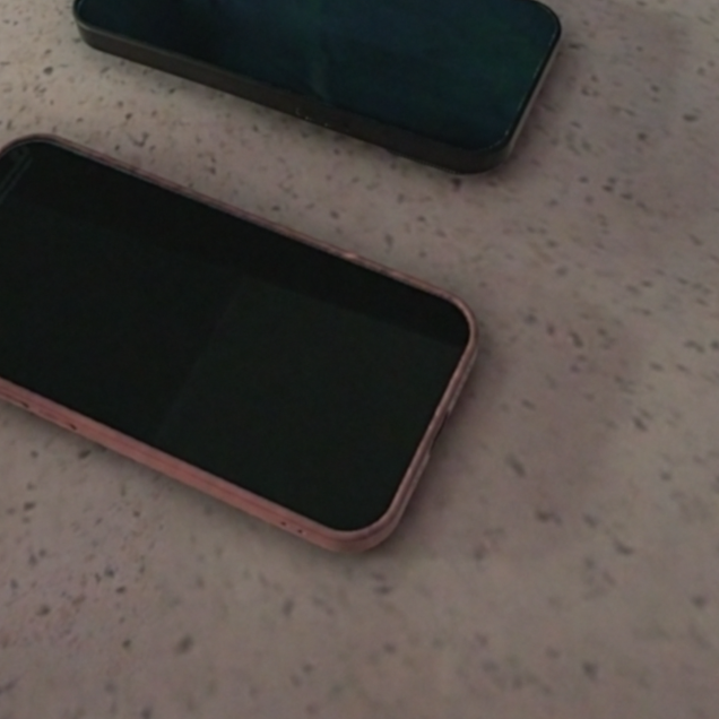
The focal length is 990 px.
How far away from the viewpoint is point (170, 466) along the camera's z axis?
24.1 centimetres

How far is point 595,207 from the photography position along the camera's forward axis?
29.0cm

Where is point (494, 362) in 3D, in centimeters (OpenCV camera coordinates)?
(3.6, 0.1, 26.5)

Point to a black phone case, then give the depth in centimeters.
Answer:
(93, 35), 31.1 centimeters

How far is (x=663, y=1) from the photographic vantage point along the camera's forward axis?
1.092ft

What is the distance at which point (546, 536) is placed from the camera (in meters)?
0.242

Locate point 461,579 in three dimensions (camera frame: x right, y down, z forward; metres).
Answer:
(0.024, 0.052, 0.238)

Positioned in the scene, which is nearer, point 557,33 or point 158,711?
point 158,711

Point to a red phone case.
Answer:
(196, 478)

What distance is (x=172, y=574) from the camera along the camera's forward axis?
238 mm

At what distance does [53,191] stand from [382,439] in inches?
4.68

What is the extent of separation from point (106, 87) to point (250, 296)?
100mm

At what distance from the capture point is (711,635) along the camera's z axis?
0.231 meters

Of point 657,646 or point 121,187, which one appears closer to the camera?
point 657,646

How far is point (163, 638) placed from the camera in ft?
0.760

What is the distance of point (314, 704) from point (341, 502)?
44 mm

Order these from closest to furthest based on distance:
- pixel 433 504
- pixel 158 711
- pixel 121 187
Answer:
pixel 158 711 → pixel 433 504 → pixel 121 187

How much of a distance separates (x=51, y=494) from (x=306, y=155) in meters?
0.123

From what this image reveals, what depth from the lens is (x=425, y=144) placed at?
0.287m
